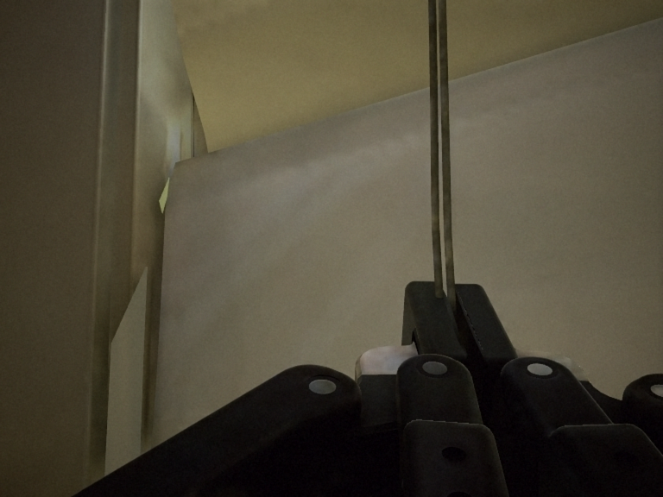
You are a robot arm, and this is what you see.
In this picture, how far from the camera is the spot at pixel (167, 34)? Give it in mm. Answer in a sentence.
The spot at pixel (167, 34) is at a depth of 403 mm.
Next: the spot at pixel (345, 128) or the spot at pixel (499, 207), which is closer to the camera? Answer in a sentence.
The spot at pixel (345, 128) and the spot at pixel (499, 207) differ in depth, and the closer of them is the spot at pixel (499, 207).
Compared with the spot at pixel (283, 242), is the spot at pixel (280, 427) closer to the camera? Answer yes or no.
Yes.
What's the distance to the spot at pixel (495, 53) from the camera position? Give it in mm. Answer in a sentence.
The z-distance from the camera to the spot at pixel (495, 53) is 317 mm.
How far is the spot at pixel (49, 388) from me, looking through this camera? Give it in mm. Answer in a sentence.
From where the picture was taken, the spot at pixel (49, 388) is about 322 mm away.
